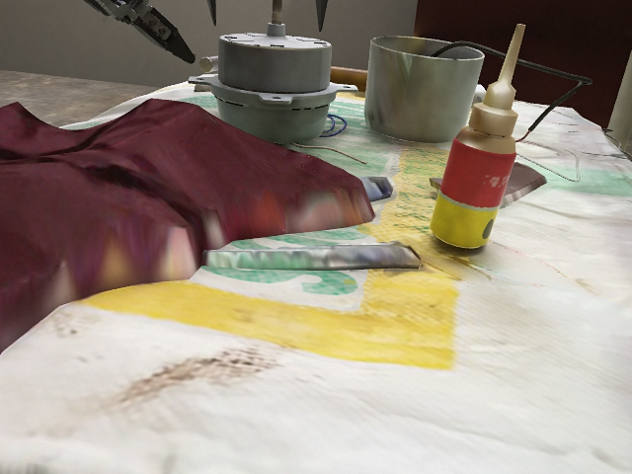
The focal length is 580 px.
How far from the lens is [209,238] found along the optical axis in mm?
320

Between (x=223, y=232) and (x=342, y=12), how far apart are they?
1.902 metres

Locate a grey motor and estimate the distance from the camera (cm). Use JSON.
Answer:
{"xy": [271, 70], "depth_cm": 48.9}

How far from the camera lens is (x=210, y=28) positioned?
216.0 centimetres

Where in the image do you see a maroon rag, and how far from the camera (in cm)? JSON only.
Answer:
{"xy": [159, 222], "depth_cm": 28.7}

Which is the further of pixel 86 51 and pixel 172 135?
pixel 86 51

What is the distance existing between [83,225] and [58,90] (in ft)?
6.913

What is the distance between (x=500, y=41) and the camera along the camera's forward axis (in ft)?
4.400

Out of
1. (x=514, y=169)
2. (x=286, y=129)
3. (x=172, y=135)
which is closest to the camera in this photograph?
(x=172, y=135)

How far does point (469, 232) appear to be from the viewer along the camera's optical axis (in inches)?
13.38

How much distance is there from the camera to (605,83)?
4.381 feet

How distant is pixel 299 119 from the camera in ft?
1.682

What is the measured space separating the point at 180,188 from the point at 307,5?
191.6cm

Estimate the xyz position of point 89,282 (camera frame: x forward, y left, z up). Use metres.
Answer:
(0.259, 0.100, -0.020)

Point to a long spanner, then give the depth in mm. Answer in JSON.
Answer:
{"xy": [399, 252], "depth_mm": 327}

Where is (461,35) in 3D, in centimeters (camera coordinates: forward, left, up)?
(135.0, -33.6, 46.6)

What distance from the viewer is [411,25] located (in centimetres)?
203.2

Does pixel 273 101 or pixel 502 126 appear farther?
pixel 273 101

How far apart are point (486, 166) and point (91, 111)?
1.819m

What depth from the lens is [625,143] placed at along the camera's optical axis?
1.135 metres
